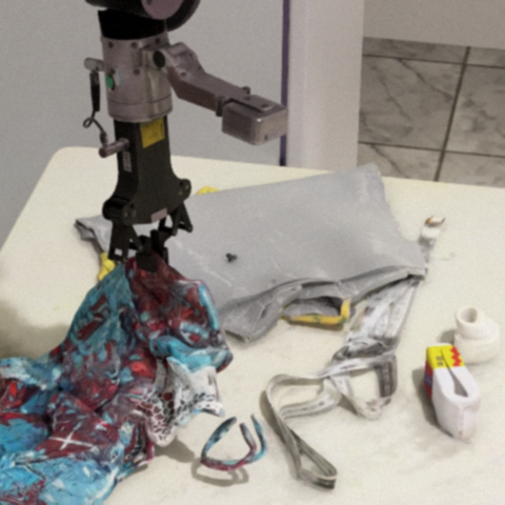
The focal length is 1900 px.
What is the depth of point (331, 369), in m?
1.832
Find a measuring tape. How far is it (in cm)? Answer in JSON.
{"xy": [374, 335], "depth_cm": 189.7}
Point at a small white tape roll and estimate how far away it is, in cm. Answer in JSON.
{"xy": [479, 327], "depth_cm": 184.1}
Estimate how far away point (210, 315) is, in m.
1.705
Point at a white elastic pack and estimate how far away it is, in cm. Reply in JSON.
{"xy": [461, 396], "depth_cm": 174.8}
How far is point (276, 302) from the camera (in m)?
1.908
